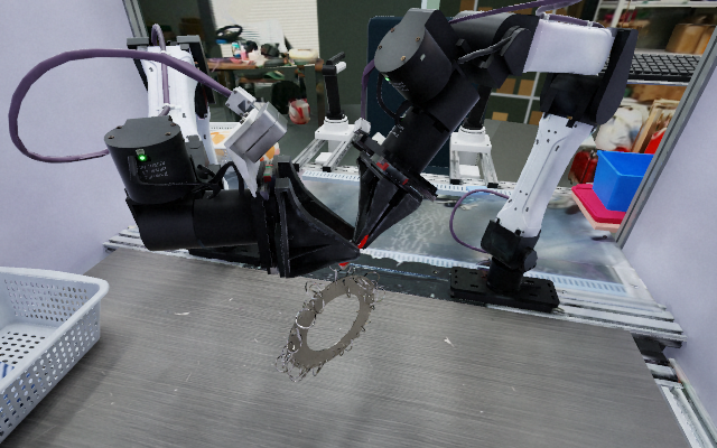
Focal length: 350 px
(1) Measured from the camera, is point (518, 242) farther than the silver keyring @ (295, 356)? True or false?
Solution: true
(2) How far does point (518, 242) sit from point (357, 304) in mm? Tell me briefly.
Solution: It's about 314 mm.
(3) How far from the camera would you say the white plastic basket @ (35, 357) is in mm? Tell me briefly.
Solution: Looks like 467 mm.
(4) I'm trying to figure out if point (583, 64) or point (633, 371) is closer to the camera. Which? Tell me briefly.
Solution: Point (583, 64), I think.
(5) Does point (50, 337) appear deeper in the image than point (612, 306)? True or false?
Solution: false
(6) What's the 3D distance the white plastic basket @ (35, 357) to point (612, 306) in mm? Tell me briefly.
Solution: Looks like 954 mm.
